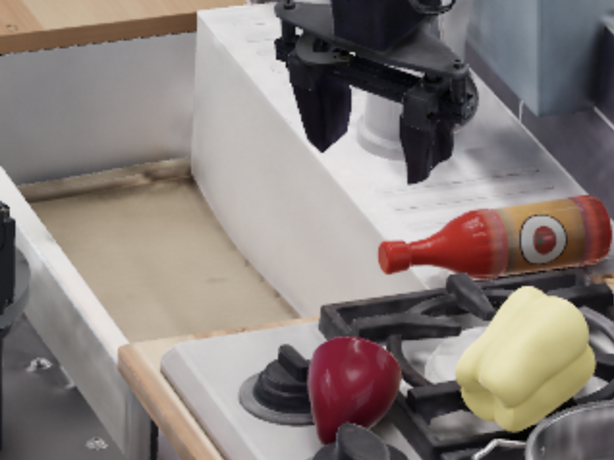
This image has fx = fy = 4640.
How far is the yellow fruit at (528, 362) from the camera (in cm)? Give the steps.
Physical size: about 6.5 cm
Endpoints: (483, 419), (575, 306)
Apparent size = sqrt((575 - 483)^2 + (419 - 306)^2) = 146 px
Distance = focal length * physical size / apparent size = 4640 * 6.5 / 146 = 206.6 cm
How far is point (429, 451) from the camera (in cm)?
203.7
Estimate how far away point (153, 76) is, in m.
2.46
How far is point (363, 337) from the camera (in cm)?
210.6
